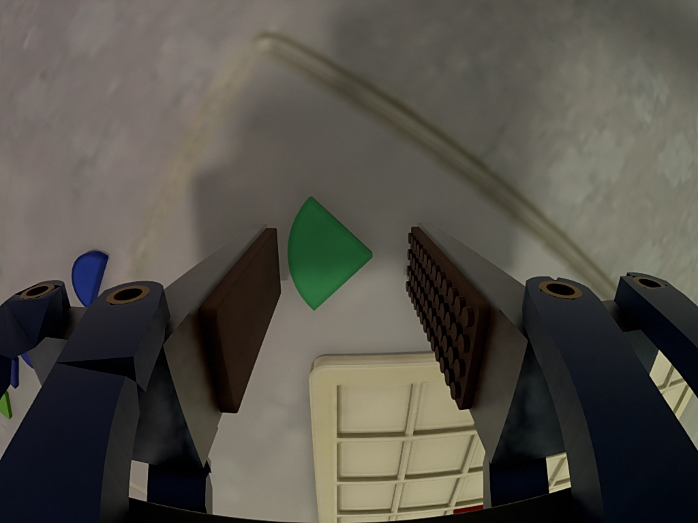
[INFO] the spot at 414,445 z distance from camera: 13 centimetres
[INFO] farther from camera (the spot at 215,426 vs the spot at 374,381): the spot at 374,381
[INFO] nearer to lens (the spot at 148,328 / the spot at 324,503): the spot at 148,328
